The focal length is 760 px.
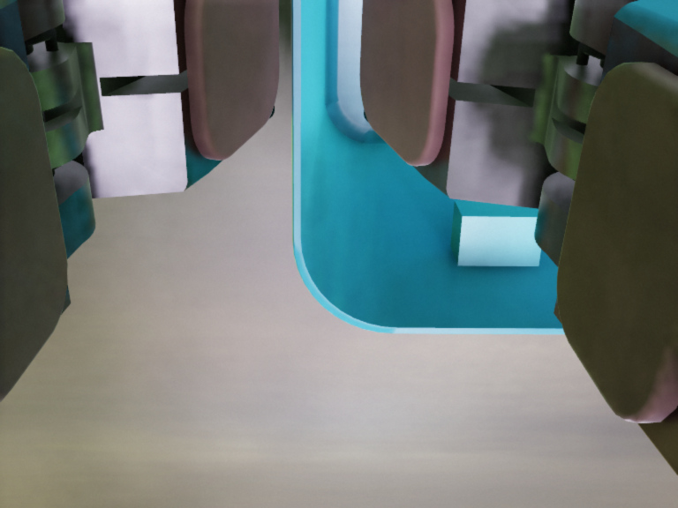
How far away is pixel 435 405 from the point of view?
325 mm

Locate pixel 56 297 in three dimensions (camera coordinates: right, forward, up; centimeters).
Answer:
(-2.9, 7.8, -0.5)

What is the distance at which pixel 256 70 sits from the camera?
125 millimetres

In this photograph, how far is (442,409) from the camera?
32.6cm

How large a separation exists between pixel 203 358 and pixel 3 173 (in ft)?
0.83

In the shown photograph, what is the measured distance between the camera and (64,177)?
10.2 cm

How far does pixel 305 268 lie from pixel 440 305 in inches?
1.34

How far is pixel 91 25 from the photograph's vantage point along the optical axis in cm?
9.9

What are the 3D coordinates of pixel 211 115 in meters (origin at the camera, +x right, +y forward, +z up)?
(-0.019, 0.111, 0.020)

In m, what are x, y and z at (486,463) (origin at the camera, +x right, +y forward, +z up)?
(0.066, 0.338, -0.093)

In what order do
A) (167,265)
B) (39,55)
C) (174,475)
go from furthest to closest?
(174,475)
(167,265)
(39,55)

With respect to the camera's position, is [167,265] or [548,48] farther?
[167,265]

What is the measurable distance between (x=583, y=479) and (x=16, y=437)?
0.25m

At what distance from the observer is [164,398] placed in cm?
32.0

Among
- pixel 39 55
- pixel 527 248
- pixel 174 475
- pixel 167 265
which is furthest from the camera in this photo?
pixel 174 475

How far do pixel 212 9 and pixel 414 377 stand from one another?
0.23 metres

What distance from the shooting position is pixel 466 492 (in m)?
0.34

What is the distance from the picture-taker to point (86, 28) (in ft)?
0.32

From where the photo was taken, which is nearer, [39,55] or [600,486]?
[39,55]

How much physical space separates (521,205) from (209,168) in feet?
0.16

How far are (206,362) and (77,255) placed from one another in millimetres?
67

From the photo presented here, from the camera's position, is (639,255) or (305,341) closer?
(639,255)

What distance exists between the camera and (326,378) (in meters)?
0.32
